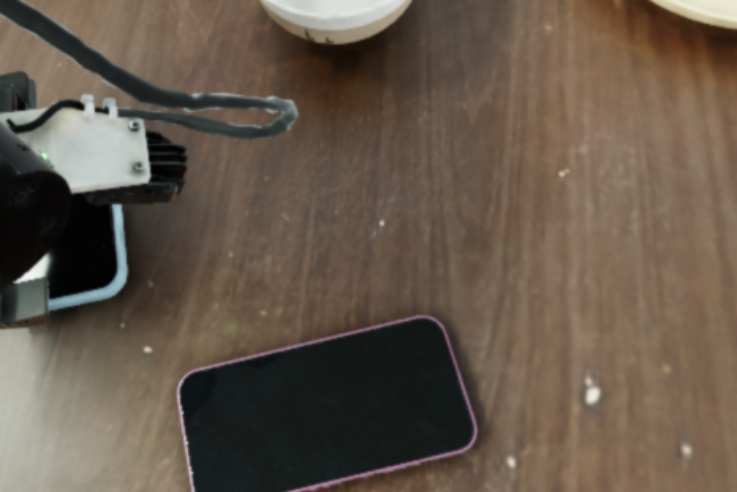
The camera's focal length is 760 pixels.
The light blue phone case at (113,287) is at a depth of 438 mm.
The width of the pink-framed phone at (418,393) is 71 mm.
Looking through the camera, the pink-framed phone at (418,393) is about 394 mm away.
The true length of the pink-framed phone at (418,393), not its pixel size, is 147 mm.
